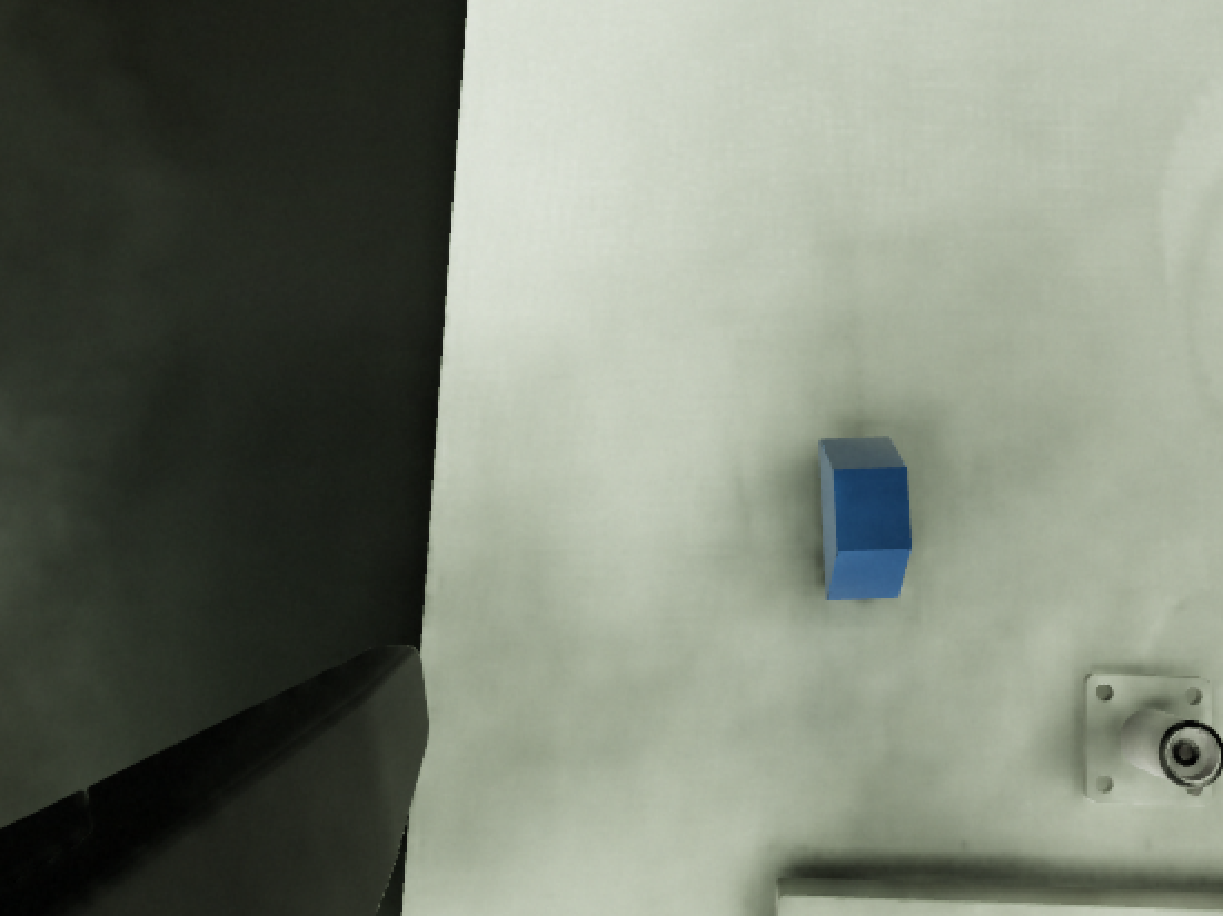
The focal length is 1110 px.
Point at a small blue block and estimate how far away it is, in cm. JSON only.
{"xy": [850, 523], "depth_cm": 13.0}
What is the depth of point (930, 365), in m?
0.16
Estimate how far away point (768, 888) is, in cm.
15.1
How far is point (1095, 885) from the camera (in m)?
0.15
